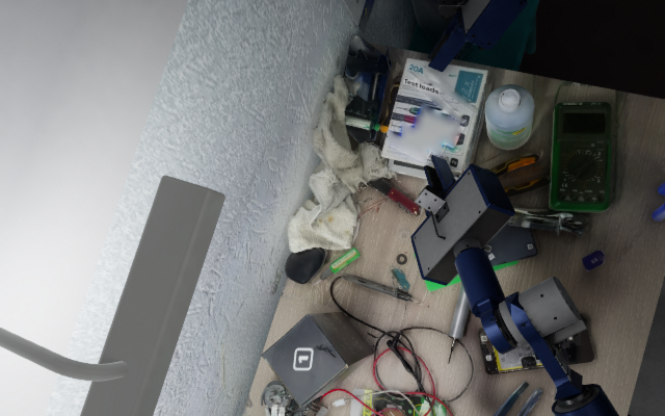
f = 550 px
Is the red handled knife at x=405, y=204 more distant from the camera than 70 cm?
yes
Measure the green multimeter at x=572, y=162 to the red handled knife at x=405, y=204, straight line. Tell me briefly.
27.1 cm or so.
Straight-line distance, pixel x=652, y=347 to the white bottle at x=520, y=122? Answer in a sentence.
My estimate is 67.6 cm.
The white cloth at x=337, y=228 or the white bottle at x=520, y=122, which one's closer? Answer in a sentence.
The nearer one is the white bottle.
